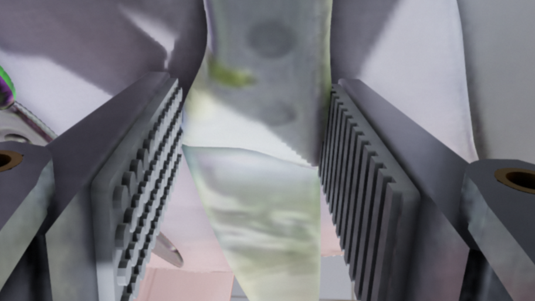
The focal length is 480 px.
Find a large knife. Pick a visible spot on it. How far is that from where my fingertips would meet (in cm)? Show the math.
Where the fingertips would meet: pixel (252, 129), depth ≈ 10.6 cm
Large knife: pixel (263, 10), depth ≈ 7.7 cm
Ahead = object depth - fingertip depth = 7.7 - 10.6 = -2.9 cm
Right of the fingertips ≈ 0.2 cm
Down from the fingertips ≈ -2.0 cm
Straight-line distance = √(ahead² + right² + down²) = √((-2.9)² + 0.2² + (-2.0)²) = 3.5 cm
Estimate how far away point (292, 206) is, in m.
0.130
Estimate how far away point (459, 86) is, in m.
0.110
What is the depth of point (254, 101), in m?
0.094
